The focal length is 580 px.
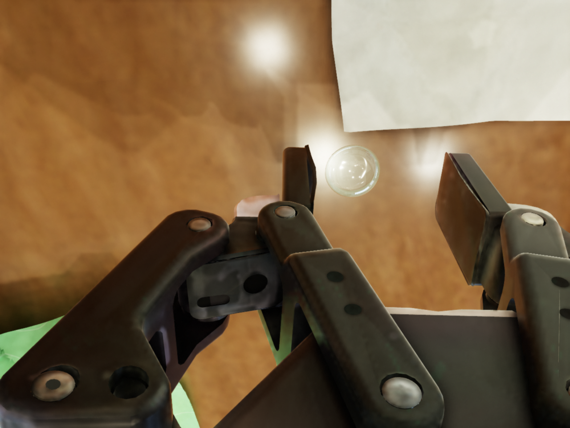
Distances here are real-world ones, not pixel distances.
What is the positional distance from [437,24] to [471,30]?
0.011 m

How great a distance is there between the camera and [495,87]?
176 millimetres

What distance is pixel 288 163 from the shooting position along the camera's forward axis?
0.155 m

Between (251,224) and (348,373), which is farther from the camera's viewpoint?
(251,224)

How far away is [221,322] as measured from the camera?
12.8 cm

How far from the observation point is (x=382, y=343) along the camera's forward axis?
0.085m

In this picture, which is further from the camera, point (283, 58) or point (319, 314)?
point (283, 58)

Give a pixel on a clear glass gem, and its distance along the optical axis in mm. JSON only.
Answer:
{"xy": [349, 162], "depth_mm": 181}

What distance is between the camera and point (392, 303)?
21.7 centimetres

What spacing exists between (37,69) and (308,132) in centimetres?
8.4

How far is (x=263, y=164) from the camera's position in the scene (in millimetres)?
189

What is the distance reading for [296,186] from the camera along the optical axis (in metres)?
0.143

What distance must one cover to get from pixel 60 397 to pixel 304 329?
4.5 cm

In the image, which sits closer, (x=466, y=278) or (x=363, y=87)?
(x=466, y=278)

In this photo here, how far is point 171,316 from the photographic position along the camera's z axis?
107 mm

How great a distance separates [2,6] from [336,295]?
0.133 m

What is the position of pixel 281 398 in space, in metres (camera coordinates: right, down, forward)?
(-0.001, 0.027, 0.083)

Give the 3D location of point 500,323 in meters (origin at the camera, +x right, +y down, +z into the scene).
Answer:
(0.038, 0.019, 0.100)
